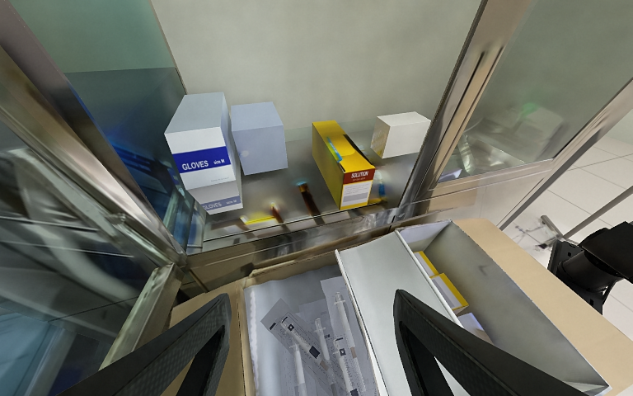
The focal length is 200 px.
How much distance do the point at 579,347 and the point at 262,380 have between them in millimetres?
436

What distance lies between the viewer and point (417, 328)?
7.0cm

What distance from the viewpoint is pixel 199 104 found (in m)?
0.398

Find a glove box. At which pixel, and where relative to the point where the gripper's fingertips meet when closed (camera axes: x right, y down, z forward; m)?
(208, 113), offset (-0.193, -0.200, 0.274)

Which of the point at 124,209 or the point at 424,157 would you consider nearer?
the point at 124,209

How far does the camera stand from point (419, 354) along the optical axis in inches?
2.95

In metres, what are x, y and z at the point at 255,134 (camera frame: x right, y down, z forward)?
(-0.122, -0.125, 0.398)

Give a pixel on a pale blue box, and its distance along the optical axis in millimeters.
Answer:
[264, 151], 428 millimeters

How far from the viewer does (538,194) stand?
52.5cm

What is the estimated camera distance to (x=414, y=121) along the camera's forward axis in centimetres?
46.4

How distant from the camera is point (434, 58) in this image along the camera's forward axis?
0.625 meters

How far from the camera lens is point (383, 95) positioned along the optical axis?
655mm

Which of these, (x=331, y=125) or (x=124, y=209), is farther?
(x=331, y=125)

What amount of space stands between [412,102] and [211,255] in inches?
30.08

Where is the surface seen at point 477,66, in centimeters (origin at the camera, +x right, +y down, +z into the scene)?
(18.2, -14.8, 22.7)

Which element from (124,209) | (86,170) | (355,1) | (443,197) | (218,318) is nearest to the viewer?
(218,318)

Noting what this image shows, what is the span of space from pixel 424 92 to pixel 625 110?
427 mm

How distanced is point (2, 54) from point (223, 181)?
0.261 m

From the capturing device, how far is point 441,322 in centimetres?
6.4
